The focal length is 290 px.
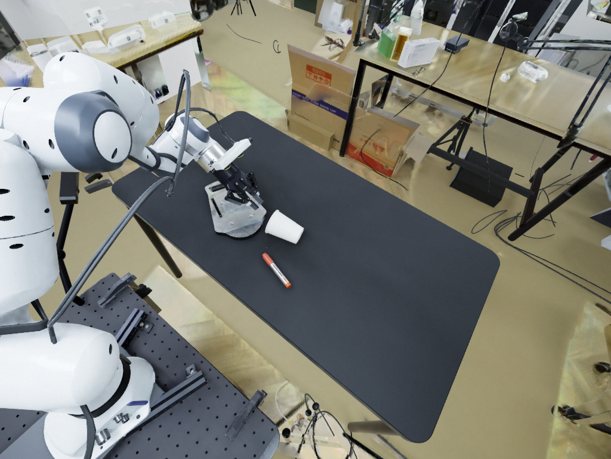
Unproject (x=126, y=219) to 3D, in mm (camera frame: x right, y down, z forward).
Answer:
(-236, -13, 380)

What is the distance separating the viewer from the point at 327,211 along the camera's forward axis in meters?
1.077

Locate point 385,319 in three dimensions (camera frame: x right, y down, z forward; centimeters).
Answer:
(23.9, 26.8, 85.9)

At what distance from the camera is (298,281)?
2.980 ft

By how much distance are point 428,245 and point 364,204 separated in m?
0.275

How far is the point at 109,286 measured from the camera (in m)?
0.846

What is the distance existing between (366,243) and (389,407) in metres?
0.488

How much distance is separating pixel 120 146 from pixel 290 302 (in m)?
0.612

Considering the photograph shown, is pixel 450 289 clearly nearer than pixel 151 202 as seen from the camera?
Yes

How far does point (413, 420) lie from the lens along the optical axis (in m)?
0.717

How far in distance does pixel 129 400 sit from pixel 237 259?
17.72 inches

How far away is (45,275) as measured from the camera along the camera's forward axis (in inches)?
14.64

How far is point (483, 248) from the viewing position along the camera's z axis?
40.71 inches

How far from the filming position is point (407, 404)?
73.5 cm

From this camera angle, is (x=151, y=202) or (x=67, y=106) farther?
(x=151, y=202)

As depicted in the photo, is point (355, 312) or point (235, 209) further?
point (235, 209)

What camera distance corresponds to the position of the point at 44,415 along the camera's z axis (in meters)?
0.635
